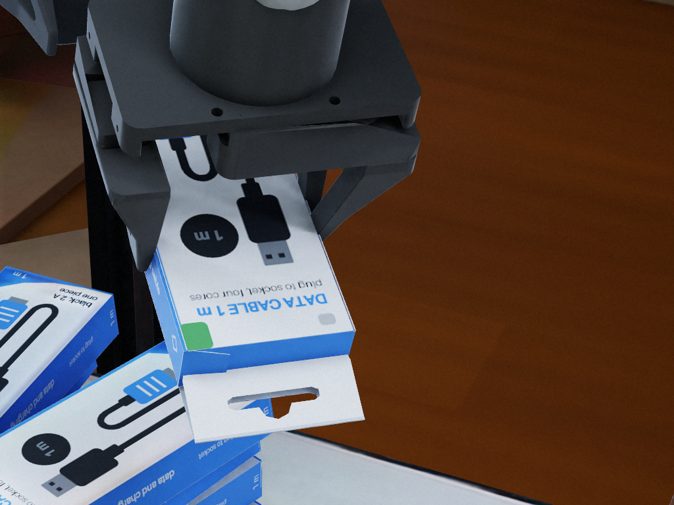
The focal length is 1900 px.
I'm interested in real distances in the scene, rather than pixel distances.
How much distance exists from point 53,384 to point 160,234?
269 mm

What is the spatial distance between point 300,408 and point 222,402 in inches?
1.10

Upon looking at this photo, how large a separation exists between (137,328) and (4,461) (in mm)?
643

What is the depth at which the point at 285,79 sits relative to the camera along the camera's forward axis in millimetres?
612

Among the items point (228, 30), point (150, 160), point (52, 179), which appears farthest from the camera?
point (52, 179)

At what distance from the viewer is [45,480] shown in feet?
2.700

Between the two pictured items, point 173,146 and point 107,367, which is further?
point 107,367

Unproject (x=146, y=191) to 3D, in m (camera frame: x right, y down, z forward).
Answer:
(-0.063, -0.020, 0.626)

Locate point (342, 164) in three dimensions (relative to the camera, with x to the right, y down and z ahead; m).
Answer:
(0.002, -0.030, 0.644)

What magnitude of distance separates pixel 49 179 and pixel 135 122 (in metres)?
2.040

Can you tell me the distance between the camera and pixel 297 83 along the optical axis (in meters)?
0.616

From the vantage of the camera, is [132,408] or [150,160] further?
[132,408]

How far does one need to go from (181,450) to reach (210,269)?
0.188 metres

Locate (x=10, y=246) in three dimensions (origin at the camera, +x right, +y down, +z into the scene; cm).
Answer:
(-43.2, -0.8, 251.8)

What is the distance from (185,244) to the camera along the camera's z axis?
26.98 inches

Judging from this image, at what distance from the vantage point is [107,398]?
0.869 meters

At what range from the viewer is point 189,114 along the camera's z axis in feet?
2.007

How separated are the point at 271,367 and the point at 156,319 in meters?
0.819

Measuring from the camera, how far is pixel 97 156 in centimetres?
63.6

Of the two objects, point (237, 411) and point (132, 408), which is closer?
point (237, 411)

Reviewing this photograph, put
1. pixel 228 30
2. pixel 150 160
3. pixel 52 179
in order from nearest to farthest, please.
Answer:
pixel 228 30 → pixel 150 160 → pixel 52 179

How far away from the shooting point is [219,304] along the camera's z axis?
669 mm

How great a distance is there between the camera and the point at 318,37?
0.605 meters
